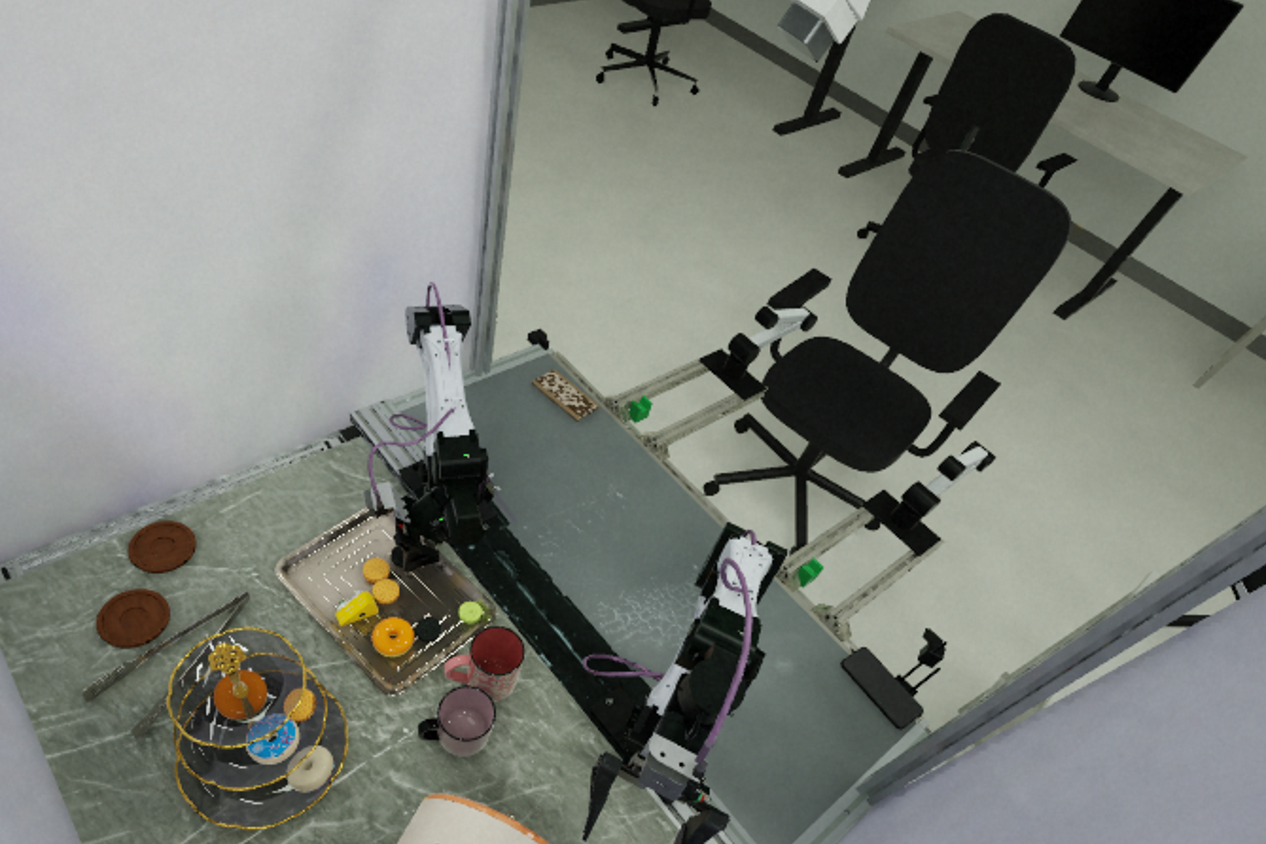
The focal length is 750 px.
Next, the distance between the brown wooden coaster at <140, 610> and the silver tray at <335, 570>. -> about 0.32 m
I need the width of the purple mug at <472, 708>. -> about 0.10 m
